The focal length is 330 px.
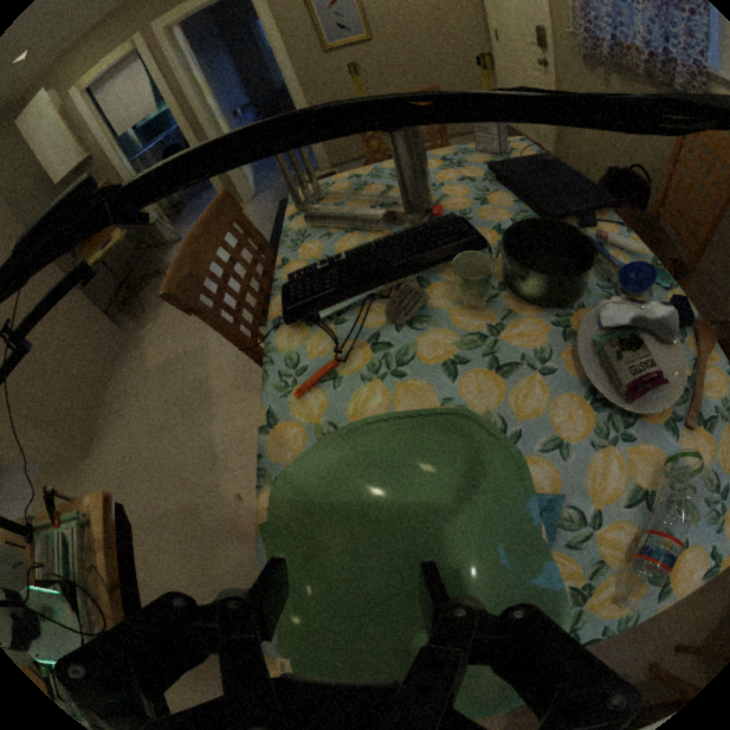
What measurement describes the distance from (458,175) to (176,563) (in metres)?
1.93

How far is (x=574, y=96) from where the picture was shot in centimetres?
3.2

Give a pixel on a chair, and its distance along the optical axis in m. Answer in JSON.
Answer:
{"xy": [215, 217], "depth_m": 0.750}

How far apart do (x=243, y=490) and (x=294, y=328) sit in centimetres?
97.8

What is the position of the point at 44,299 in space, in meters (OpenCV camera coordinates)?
(-0.520, -0.092, 0.349)

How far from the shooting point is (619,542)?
313 millimetres

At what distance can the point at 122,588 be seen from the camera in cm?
41.6

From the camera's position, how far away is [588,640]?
256mm

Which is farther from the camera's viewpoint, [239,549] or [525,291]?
[239,549]

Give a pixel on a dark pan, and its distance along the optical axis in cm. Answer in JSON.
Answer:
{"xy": [543, 251], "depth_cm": 60.4}

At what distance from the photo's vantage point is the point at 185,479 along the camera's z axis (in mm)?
1423

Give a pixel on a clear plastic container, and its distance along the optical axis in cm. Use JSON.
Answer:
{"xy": [682, 463], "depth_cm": 28.1}

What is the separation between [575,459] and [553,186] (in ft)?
2.23

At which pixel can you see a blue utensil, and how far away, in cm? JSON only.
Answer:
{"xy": [638, 271], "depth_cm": 49.3}

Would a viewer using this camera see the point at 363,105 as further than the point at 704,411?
No

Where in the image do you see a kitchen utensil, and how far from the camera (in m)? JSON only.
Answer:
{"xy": [401, 320], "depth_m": 0.605}

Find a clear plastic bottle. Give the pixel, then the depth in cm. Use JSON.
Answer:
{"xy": [659, 563], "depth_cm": 23.4}

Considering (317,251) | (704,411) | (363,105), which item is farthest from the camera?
(317,251)

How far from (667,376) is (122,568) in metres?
1.05

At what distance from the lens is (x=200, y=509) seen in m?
1.32

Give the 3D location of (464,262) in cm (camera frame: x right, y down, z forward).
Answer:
(17.8, -18.2, 55.2)

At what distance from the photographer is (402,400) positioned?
529 mm

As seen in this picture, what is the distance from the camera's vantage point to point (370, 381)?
564 mm
